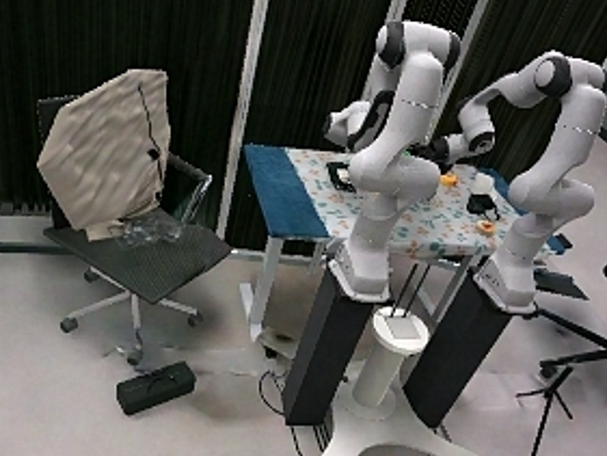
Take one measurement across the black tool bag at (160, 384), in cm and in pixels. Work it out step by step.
Actual size ≈ 28.3 cm
Endpoints: (118, 401), (192, 373)
Size in the image = sqrt((192 - 118)^2 + (401 - 373)^2) = 79 px
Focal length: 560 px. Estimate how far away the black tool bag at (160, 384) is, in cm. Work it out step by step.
Depth = focal length * actual size / size in the image = 560 * 28.3 / 79 = 200.6 cm
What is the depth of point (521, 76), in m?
1.696
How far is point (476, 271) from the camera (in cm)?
185.2
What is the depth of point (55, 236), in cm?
200.3
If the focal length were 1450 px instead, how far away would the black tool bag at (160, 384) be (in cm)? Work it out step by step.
Depth = focal length * actual size / size in the image = 1450 * 28.3 / 79 = 519.4 cm
